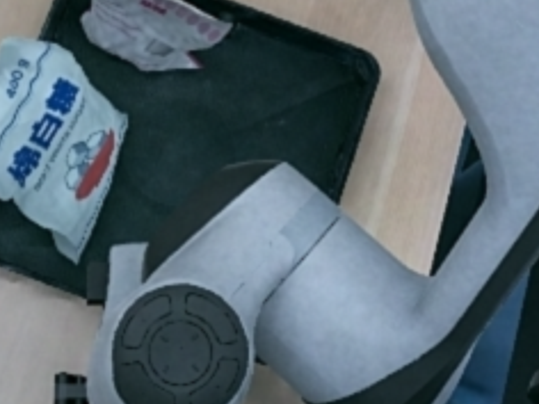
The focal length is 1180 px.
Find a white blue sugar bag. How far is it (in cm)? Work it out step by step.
Pixel: (55, 144)
Opposite edges: (18, 206), (76, 61)
Span in the image = √((76 − 18)² + (206 − 61)²) = 156 px
True span ≈ 11.5 cm
Distance = focal length × true span ÷ span in the image = 1180 × 11.5 ÷ 156 = 87.0 cm
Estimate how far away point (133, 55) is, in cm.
97.3
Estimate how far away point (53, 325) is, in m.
0.934
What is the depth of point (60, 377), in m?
0.823
